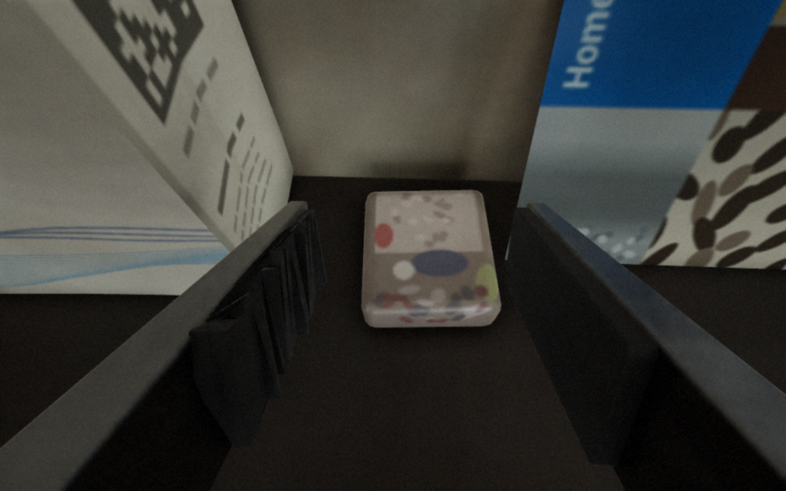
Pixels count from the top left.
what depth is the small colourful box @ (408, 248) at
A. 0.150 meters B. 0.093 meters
A
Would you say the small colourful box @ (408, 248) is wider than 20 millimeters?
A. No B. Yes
B
